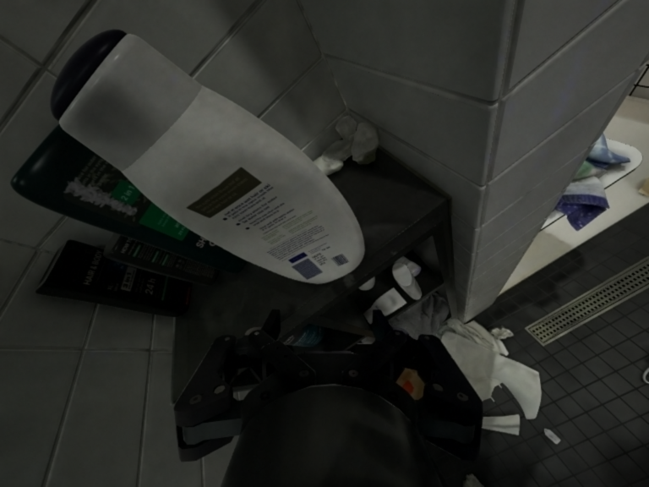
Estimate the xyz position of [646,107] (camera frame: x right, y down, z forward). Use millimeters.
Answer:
(1289, -542, 852)

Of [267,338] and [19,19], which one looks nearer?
[267,338]

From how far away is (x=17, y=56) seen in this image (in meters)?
0.182

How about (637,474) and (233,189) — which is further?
(637,474)

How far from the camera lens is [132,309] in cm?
31.6

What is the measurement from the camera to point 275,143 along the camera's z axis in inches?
4.64

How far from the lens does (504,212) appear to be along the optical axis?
0.768 feet

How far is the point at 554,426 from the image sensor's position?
695 millimetres

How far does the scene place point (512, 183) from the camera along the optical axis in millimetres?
194

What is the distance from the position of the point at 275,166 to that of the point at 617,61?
23.1cm

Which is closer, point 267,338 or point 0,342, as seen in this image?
point 267,338

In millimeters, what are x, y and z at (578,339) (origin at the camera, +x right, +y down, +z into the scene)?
(881, 333, 740)

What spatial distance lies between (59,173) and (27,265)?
7.93 inches

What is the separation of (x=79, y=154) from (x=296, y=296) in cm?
24.2

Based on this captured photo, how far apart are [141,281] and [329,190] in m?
0.339

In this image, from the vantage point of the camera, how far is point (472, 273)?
1.206ft

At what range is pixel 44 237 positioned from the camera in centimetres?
28.3
